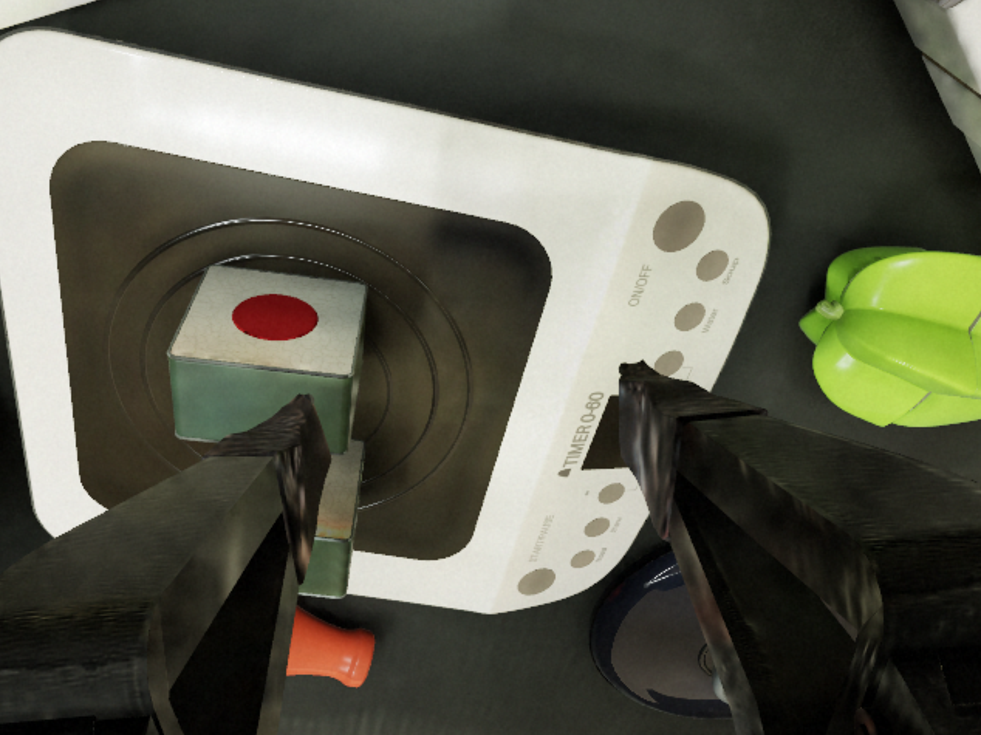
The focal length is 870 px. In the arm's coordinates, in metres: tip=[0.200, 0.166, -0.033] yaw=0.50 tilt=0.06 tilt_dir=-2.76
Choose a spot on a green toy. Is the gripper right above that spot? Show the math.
Green toy: at (916, 299)
Where the gripper would land: (467, 248)
Offset right in the picture ≈ 0.108 m
Offset up in the picture ≈ -0.021 m
Picture right, in the arm's axes = (cos(yaw), sin(yaw)) = (cos(0.50), sin(0.50)) = (0.878, 0.479)
Picture up, in the arm's axes = (-sin(yaw), cos(yaw)) = (-0.479, 0.878)
Move = offset right * picture right + offset up * picture up = 0.108 * (0.878, 0.479) + (-0.021) * (-0.479, 0.878) = (0.105, 0.033) m
New position = tip + move = (0.200, 0.166) + (0.105, 0.033) = (0.305, 0.199) m
Length of the move = sqrt(0.105^2 + 0.033^2) = 0.110 m
Lined up (within 0.02 m)? 0.110 >= 0.02, so no
